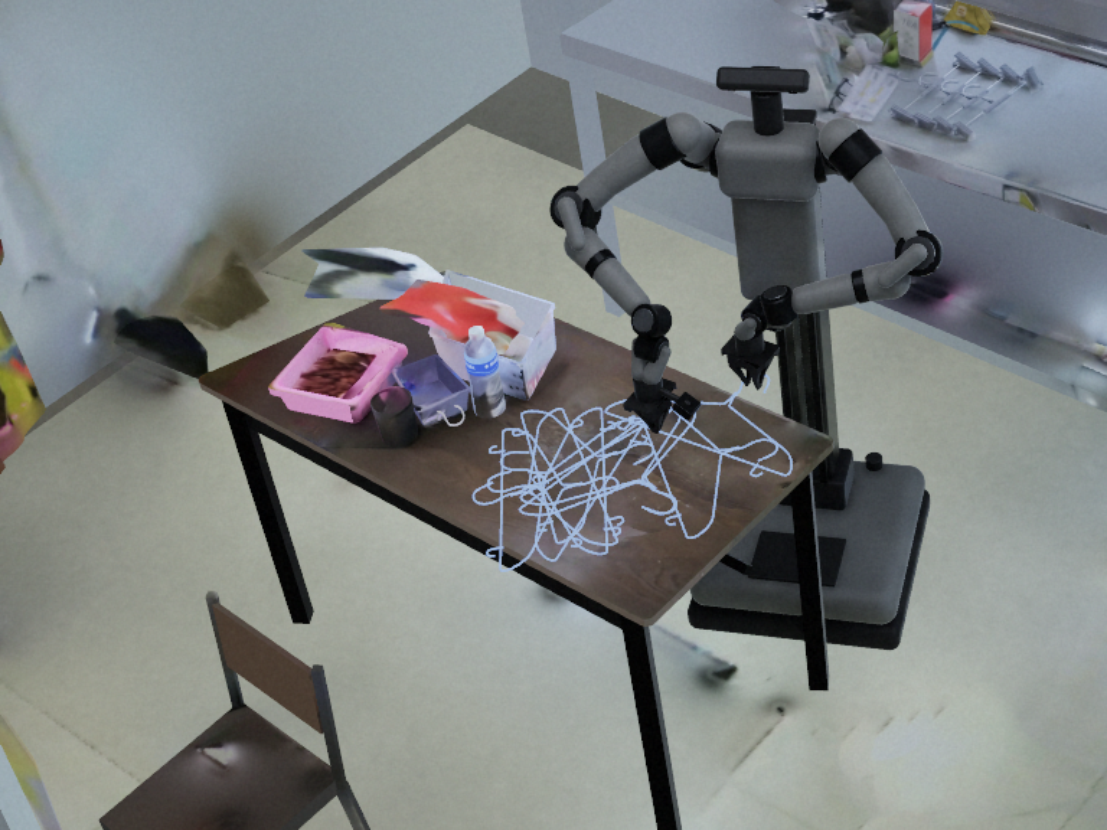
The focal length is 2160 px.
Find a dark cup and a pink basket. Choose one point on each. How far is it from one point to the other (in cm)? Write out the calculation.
Dark cup: pixel (401, 418), depth ~ 446.2 cm
Pink basket: pixel (336, 359), depth ~ 470.0 cm
Difference in the image plane ~ 20.4 cm
Depth difference = 470.0 - 446.2 = 23.8 cm
Straight-line distance = sqrt(difference in the image plane**2 + depth difference**2) = sqrt(20.4**2 + 23.8**2) = 31.3 cm
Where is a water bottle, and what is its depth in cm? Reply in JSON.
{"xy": [487, 384], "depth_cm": 447.7}
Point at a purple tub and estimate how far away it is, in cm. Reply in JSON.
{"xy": [428, 385], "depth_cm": 464.5}
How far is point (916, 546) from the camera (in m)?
4.995
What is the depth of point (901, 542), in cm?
489.1
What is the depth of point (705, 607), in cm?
493.3
